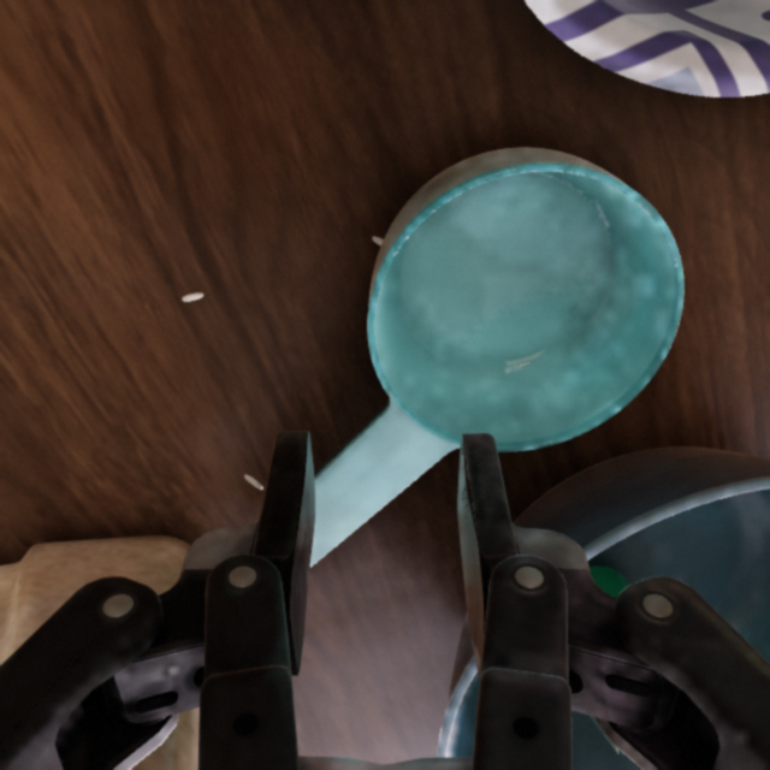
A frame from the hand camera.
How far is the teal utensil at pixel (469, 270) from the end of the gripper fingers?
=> 8.5 cm
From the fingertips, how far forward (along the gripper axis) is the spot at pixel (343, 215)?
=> 8.2 cm
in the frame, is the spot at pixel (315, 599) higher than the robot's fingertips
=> No
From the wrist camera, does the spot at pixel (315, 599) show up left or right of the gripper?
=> Left
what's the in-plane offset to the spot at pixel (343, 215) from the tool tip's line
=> 1.2 cm left, 2.6 cm up
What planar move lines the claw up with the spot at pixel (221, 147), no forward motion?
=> 4.3 cm left, 4.6 cm up
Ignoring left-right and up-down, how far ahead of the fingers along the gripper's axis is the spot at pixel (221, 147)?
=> 7.8 cm
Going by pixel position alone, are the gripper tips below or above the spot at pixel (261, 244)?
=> Below
